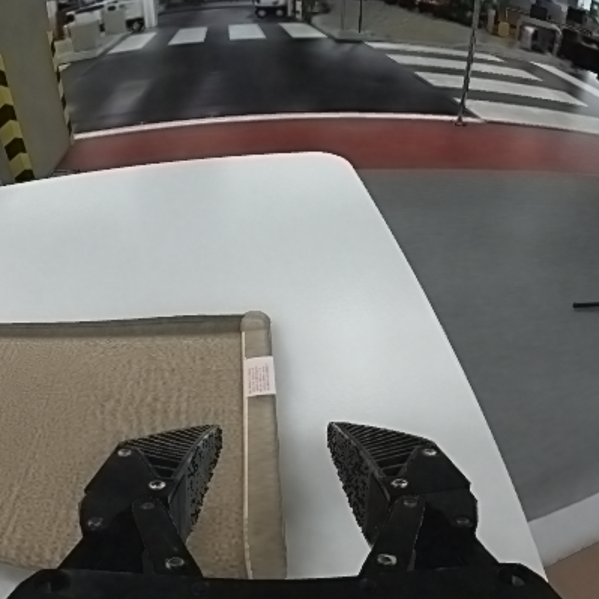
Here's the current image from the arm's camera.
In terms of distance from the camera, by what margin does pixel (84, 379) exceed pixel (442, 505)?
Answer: Pixel (84, 379) sits 135 mm further back.
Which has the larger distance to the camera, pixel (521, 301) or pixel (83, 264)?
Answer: Pixel (521, 301) is more distant.
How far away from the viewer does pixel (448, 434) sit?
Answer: About 227 mm from the camera.
